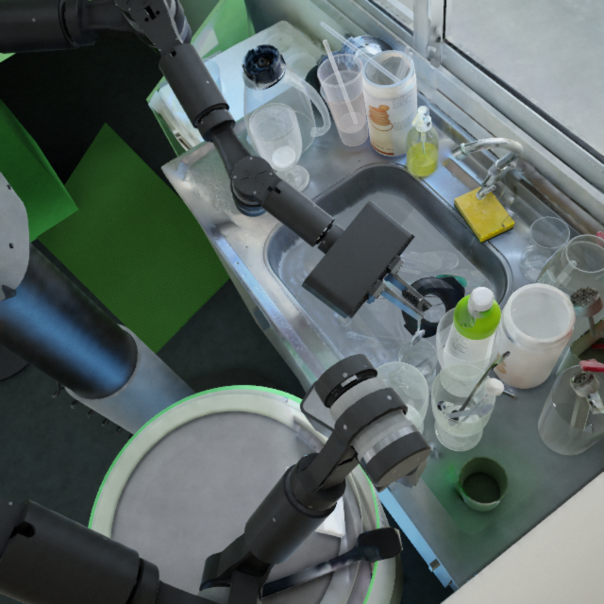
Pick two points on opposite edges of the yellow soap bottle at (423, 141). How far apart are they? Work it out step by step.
Physical span ≈ 6.3 cm
Endpoints: (405, 141), (438, 141)
Span in pixels = 438 - 405 = 33 px
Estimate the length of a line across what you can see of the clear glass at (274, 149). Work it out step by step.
Physical span ≈ 8.6 cm
Endpoints: (259, 154), (301, 142)
Span in pixels = sqrt((301 - 259)^2 + (154 - 142)^2) = 44 px
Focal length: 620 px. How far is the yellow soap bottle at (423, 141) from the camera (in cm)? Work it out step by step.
Distance from the camera = focal length * physical span / span in pixels = 620 * 6.3 / 33 = 118.4 cm
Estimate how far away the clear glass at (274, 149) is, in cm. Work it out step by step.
Distance from the camera = focal length * physical span / span in pixels = 620 * 8.6 / 44 = 121.2 cm
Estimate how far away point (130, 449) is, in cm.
91.6
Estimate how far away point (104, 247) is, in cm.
247.8
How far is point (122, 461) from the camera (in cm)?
91.1
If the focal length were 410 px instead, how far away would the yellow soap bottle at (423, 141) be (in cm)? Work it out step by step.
Distance from the camera = focal length * physical span / span in pixels = 410 * 6.3 / 33 = 78.3 cm
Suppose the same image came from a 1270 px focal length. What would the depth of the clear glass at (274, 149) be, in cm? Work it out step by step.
Distance from the camera = focal length * physical span / span in pixels = 1270 * 8.6 / 44 = 248.2 cm
